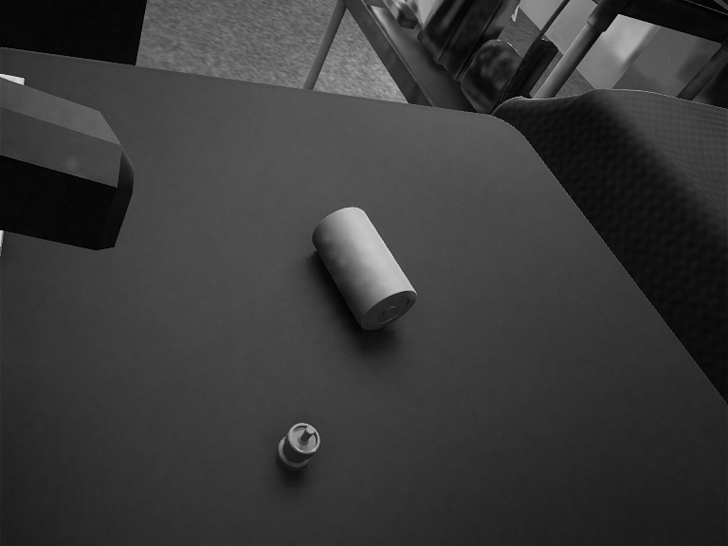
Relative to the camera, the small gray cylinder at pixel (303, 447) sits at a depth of 24.4 cm.
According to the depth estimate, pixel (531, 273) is 41.2 cm from the camera.
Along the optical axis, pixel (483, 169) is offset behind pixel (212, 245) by 16.6 cm.
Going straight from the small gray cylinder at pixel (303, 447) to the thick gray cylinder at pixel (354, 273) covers 9.4 cm.
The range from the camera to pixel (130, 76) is 37.2 cm.
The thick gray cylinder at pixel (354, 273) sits 30.4 cm from the camera.
